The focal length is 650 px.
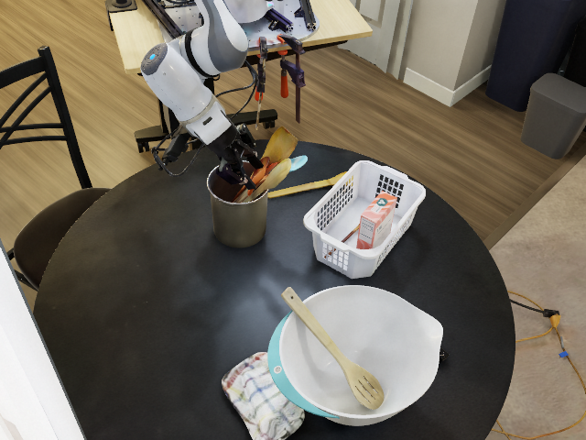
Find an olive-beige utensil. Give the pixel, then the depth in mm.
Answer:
(281, 167), 1395 mm

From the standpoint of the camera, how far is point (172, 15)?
1.85m

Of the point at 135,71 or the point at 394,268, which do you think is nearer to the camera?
the point at 394,268

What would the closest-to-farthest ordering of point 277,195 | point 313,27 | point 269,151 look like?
1. point 269,151
2. point 277,195
3. point 313,27

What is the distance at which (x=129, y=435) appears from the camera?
4.031ft

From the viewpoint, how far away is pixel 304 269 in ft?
5.00

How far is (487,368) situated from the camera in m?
1.36

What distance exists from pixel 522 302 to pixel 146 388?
162.8cm

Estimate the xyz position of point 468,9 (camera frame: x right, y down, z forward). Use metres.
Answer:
(0.793, -0.951, 2.948)

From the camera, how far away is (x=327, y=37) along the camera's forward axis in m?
1.83

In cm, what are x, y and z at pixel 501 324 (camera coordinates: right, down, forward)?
(46.1, 23.2, 144.1)

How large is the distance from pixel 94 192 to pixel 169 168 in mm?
441

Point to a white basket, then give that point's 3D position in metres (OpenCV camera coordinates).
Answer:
(337, 229), at (0.110, 0.024, 1.612)

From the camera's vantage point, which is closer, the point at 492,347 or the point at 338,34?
the point at 492,347

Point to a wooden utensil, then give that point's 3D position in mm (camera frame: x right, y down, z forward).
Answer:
[354,380], at (120, 313, 1270)

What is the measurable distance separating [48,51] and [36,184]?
102.7 centimetres

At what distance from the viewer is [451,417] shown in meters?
1.28

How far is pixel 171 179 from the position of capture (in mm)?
1714

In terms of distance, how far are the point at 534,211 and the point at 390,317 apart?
67.64 inches

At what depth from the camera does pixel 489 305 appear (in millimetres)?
1476
